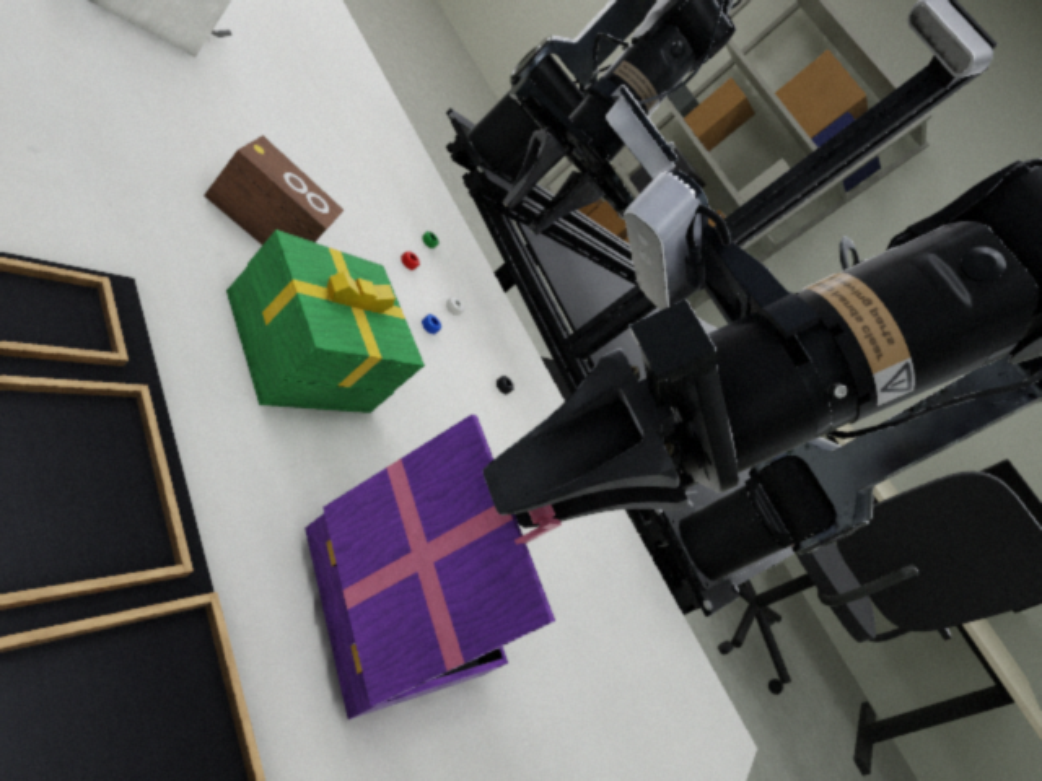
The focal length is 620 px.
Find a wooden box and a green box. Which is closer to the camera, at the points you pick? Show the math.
Wooden box: at (285, 205), depth ~ 44.7 cm
Green box: at (248, 314), depth ~ 39.5 cm
Compare the depths: 39.5 < 44.7
Closer: green box
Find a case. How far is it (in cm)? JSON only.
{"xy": [401, 614], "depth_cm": 30.0}
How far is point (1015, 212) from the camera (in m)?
0.23
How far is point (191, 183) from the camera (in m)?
0.45
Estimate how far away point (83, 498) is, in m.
0.27
